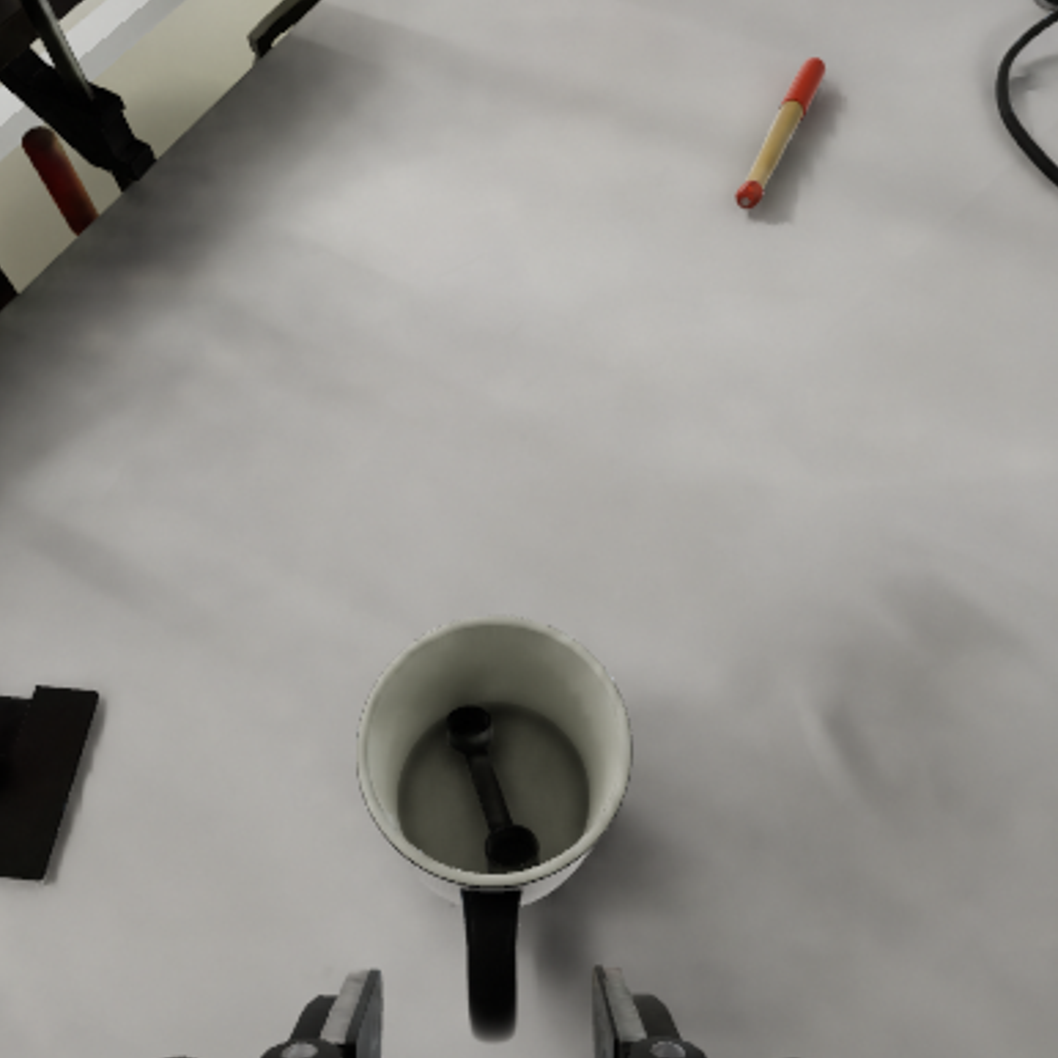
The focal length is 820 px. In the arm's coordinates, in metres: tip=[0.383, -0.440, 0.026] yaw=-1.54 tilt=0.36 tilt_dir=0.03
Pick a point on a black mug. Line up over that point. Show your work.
Black mug: at (423, 809)
Spot straight below the gripper: (487, 997)
Offset right in the picture ≈ -0.026 m
Offset up in the picture ≈ 0.064 m
Picture right, in the arm's axes = (cos(yaw), sin(yaw)) = (cos(-1.54), sin(-1.54)) = (0.031, -1.000)
Picture up, in the arm's axes = (-sin(yaw), cos(yaw)) = (1.000, 0.031)
Move = offset right × picture right + offset up × picture up = -0.026 × (0.031, -1.000) + 0.064 × (1.000, 0.031) = (0.063, 0.028) m
New position = tip + move = (0.383, -0.440) + (0.063, 0.028) = (0.446, -0.412) m
Length of the move = √(0.063² + 0.028²) = 0.069 m
Lined up before moving (within 0.02 m)? 0.069 ≥ 0.02, so no
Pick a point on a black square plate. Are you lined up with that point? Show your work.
Black square plate: at (4, 812)
Spot straight below the gripper: (487, 997)
Offset right in the picture ≈ -0.194 m
Offset up in the picture ≈ 0.063 m
Picture right, in the arm's axes = (cos(yaw), sin(yaw)) = (cos(-1.54), sin(-1.54)) = (0.031, -1.000)
Picture up, in the arm's axes = (-sin(yaw), cos(yaw)) = (1.000, 0.031)
Move = offset right × picture right + offset up × picture up = -0.194 × (0.031, -1.000) + 0.063 × (1.000, 0.031) = (0.057, 0.196) m
New position = tip + move = (0.383, -0.440) + (0.057, 0.196) = (0.440, -0.244) m
Length of the move = √(0.057² + 0.196²) = 0.204 m
Lined up (within 0.02 m)? 0.204 ≥ 0.02, so no
